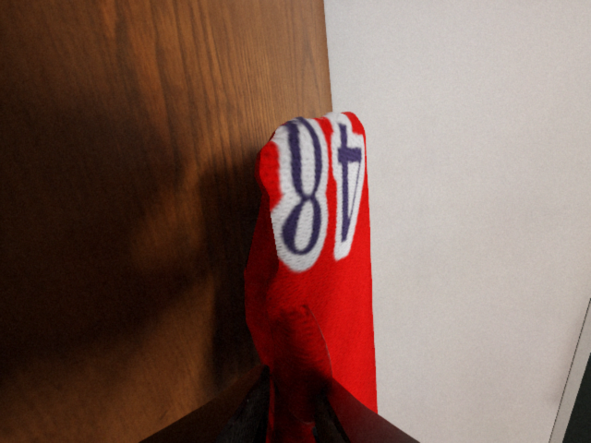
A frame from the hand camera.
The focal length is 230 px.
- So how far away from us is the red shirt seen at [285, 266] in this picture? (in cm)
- roughly 6.6cm
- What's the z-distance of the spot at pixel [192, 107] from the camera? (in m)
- roughly 0.139m
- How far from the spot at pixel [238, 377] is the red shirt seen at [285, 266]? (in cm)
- roughly 16.3cm
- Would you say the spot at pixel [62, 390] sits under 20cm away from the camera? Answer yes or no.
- yes
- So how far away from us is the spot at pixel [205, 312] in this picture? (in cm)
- roughly 14.9cm
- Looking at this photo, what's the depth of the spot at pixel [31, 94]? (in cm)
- roughly 8.0cm
